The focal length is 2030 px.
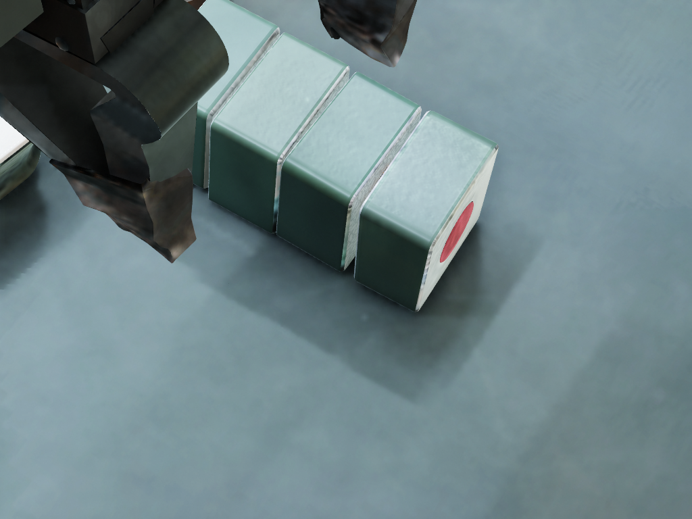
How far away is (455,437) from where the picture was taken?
52.8 cm

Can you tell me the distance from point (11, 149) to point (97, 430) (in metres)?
0.076

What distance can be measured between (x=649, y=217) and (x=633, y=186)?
0.011m

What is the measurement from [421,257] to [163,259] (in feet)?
0.247

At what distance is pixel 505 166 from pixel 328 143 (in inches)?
2.66

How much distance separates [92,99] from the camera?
368 mm

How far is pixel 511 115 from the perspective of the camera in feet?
1.910

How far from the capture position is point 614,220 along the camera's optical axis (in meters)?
0.566

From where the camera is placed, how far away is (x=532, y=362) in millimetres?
541

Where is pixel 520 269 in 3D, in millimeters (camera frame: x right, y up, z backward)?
(48, -3, -556)

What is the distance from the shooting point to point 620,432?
532 millimetres

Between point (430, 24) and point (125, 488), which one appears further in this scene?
point (430, 24)

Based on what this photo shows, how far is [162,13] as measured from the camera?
12.89 inches

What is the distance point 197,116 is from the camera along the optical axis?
53.2cm

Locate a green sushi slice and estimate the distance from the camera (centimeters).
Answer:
[442,211], 51.8 centimeters

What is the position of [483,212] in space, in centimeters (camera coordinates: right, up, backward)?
(3.8, 1.3, -56.5)

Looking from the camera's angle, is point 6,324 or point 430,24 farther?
point 430,24
